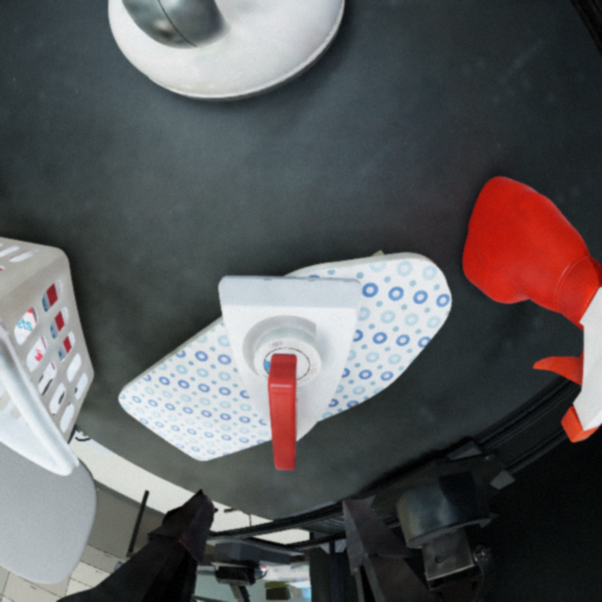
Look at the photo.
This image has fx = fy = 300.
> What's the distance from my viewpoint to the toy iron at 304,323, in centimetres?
14.6 centimetres
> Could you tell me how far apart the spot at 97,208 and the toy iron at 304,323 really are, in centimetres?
16.6 centimetres
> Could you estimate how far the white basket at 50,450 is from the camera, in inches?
5.6 inches
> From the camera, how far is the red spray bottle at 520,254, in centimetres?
12.2 centimetres
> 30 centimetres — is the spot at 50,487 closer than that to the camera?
No
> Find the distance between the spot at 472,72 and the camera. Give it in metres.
0.123 metres
